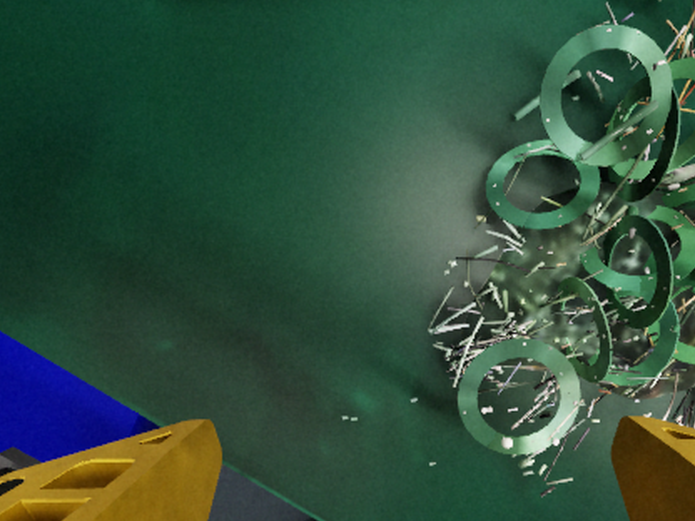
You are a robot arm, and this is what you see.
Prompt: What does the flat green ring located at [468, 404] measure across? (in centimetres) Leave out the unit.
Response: 7

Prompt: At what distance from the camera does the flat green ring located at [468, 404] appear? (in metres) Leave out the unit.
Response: 0.23

